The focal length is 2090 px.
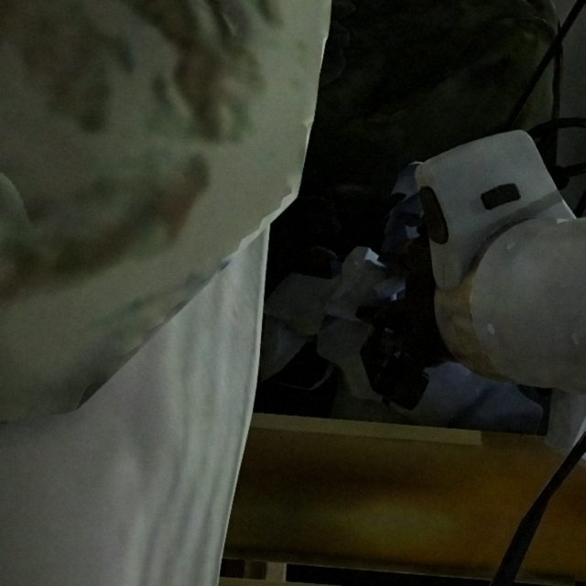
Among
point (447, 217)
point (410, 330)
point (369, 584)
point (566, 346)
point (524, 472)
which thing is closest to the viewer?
point (566, 346)

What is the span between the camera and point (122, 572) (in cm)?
68.4

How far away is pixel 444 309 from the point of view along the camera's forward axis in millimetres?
1090

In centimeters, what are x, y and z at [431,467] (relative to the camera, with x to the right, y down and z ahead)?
(8.5, 10.7, 127.4)

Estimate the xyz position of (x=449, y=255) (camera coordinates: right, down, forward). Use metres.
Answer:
(0.081, -0.020, 1.079)

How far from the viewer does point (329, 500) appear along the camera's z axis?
130.8 centimetres

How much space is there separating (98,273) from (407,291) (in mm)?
467

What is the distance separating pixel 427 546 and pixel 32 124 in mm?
682

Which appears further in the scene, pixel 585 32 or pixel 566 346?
pixel 585 32

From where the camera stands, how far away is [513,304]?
1.014 m

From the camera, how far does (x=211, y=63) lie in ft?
2.482

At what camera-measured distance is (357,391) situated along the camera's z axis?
4.304ft

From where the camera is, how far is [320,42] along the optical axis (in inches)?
31.10

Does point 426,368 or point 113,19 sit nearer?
point 113,19

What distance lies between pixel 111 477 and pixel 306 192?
2.317 feet

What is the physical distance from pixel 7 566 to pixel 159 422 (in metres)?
0.097

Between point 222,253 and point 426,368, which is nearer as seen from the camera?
point 222,253

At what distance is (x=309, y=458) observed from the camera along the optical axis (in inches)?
50.04

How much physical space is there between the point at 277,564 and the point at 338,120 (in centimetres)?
45.3

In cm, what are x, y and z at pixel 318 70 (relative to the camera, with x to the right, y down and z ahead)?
(0.9, -8.3, 78.1)

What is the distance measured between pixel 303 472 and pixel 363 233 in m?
0.210

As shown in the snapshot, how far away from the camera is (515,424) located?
1.287 m

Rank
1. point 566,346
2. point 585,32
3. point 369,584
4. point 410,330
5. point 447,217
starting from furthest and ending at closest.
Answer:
point 369,584
point 585,32
point 410,330
point 447,217
point 566,346
